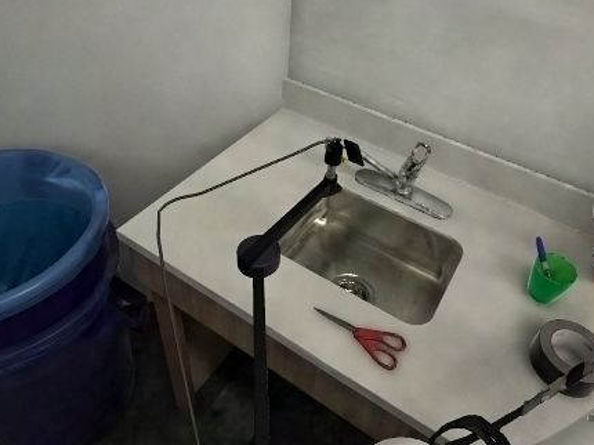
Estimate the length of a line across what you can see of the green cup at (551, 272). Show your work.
Actual span ~ 9.9 cm
Edge pixels: (529, 295), (565, 259)
Span in pixels = sqrt((565 - 529)**2 + (295 - 259)**2) = 51 px
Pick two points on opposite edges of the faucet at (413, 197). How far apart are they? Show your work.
Actual span ~ 25.2 cm
Edge pixels: (356, 171), (451, 214)
Span in pixels = sqrt((451 - 356)**2 + (214 - 171)**2) = 104 px
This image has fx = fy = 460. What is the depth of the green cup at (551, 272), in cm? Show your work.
Distance from the camera = focal length * actual span / span in pixels = 460 * 9.9 / 51 = 89.3 cm
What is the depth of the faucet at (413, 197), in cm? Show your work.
Distance from the camera = focal length * actual span / span in pixels = 460 * 25.2 / 104 = 111.5 cm
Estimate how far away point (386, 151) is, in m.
1.277
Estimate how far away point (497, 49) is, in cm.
99.7
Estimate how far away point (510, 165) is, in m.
1.104
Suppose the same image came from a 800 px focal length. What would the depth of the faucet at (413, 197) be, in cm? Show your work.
Distance from the camera = focal length * actual span / span in pixels = 800 * 25.2 / 104 = 193.8 cm
